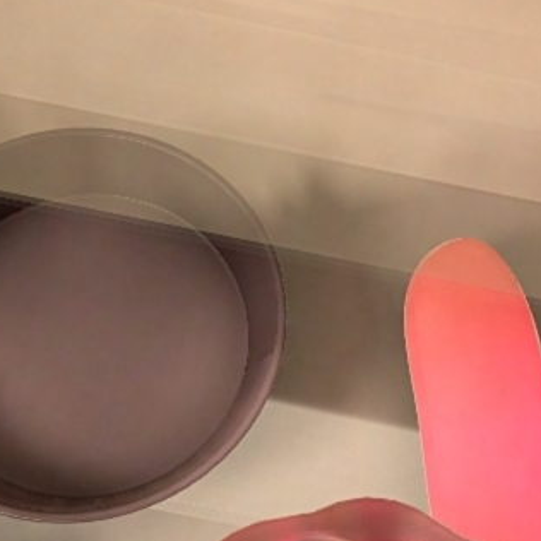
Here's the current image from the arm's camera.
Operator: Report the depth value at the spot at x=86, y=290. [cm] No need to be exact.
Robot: 20 cm
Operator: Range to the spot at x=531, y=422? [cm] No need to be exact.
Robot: 19 cm
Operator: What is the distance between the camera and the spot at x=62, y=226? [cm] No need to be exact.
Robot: 21 cm
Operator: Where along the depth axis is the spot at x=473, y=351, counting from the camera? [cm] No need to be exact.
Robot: 19 cm
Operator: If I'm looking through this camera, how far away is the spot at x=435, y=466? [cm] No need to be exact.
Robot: 18 cm
